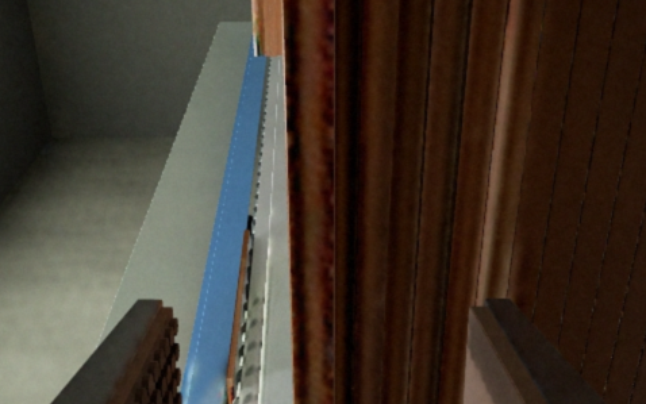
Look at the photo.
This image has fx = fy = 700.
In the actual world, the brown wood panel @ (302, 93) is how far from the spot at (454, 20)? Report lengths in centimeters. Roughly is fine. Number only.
7
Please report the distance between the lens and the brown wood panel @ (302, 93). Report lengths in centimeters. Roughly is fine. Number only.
12
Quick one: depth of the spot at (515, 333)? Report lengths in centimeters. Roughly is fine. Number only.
11
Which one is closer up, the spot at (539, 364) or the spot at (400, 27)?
spot at (539, 364)
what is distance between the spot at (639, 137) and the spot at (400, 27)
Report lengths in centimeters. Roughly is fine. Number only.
7
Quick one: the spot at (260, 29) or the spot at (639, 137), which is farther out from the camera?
spot at (260, 29)
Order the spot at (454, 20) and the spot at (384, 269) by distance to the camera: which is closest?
spot at (454, 20)
